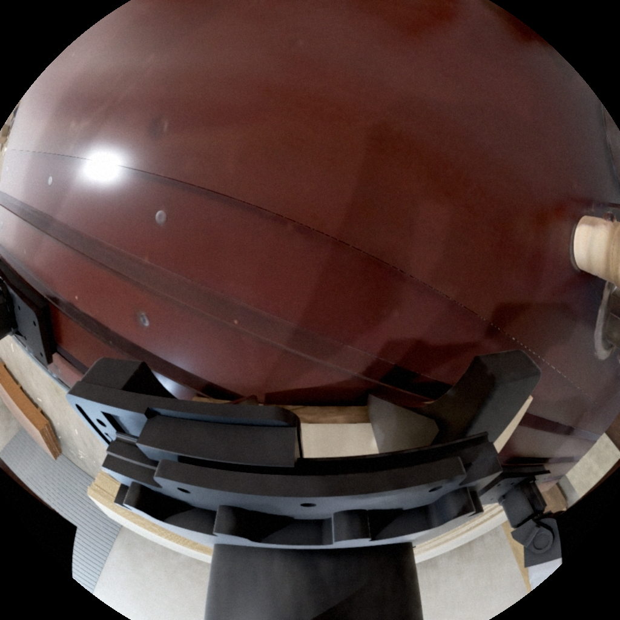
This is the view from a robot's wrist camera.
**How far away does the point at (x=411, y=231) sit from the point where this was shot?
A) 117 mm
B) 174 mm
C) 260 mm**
A)

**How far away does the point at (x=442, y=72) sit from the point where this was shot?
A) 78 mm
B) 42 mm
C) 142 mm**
A)

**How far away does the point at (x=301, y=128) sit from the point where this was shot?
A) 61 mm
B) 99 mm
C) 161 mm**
B)

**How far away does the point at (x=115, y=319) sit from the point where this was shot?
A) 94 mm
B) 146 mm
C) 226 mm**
B)

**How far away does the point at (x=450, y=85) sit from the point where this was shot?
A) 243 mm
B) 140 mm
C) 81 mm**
C)

